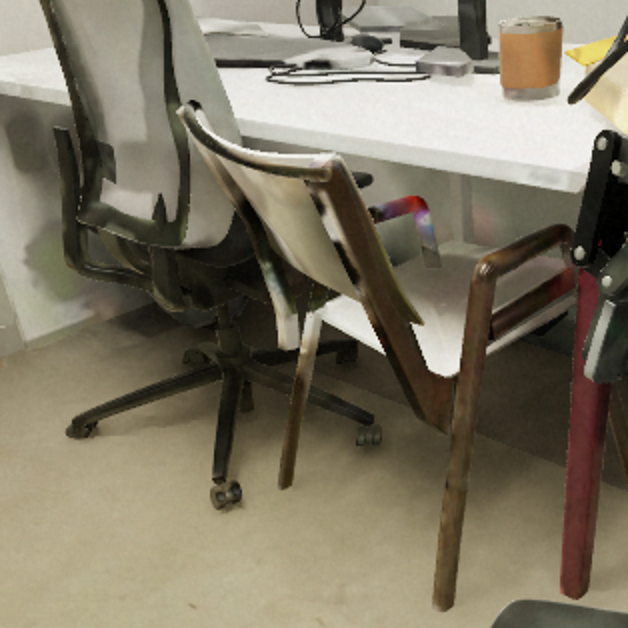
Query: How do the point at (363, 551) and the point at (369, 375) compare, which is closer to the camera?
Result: The nearer one is the point at (363, 551).
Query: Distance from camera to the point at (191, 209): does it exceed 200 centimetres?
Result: No.
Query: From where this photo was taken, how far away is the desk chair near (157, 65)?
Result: Estimated at 157 centimetres.
